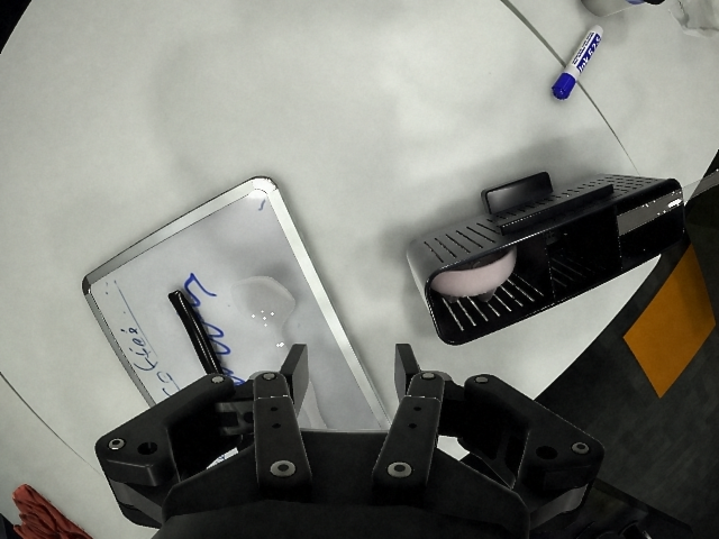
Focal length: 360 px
In the plane normal to the approach direction, the tool must move to align with the black container at (589, 250) by 218 mm right and 45 mm up.
Aligning the claw with the blue white marker at (590, 38) in the tool frame takes 257 mm right and 280 mm up.
Moving straight along its axis, the tool tip reaches the level of the clear spoon at (269, 294) after 161 mm.
Lining my fingers up with the black spoon at (187, 309) takes a sideways move of 175 mm left.
In the wrist camera view, aligning the jaws with the surface at (335, 276) takes a move of 20 mm left and 11 mm up.
